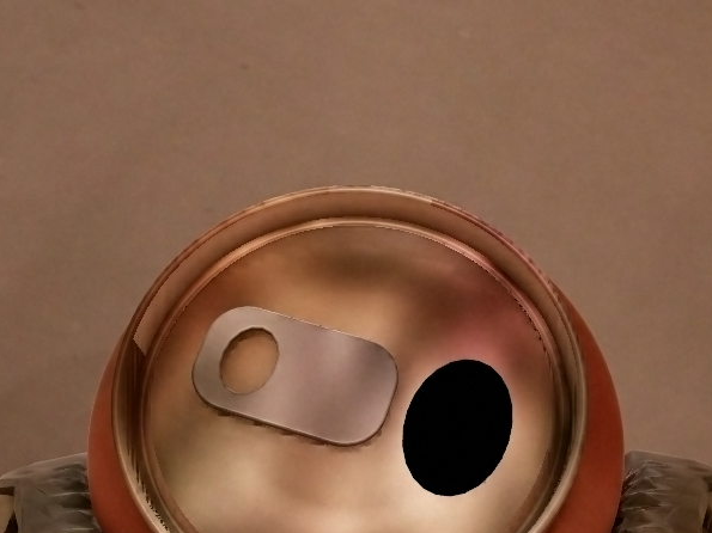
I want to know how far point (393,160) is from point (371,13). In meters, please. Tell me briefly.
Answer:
They're about 0.047 metres apart.
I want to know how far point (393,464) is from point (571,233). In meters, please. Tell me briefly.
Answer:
They're about 0.168 metres apart.
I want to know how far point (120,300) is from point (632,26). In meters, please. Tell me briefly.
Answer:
They're about 0.150 metres apart.
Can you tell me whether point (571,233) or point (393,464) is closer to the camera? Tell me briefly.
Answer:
Point (393,464).
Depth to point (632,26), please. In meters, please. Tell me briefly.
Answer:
Roughly 0.337 metres from the viewpoint.
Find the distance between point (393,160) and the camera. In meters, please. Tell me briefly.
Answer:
About 0.318 metres.
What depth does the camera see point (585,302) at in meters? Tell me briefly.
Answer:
0.297 metres, roughly.
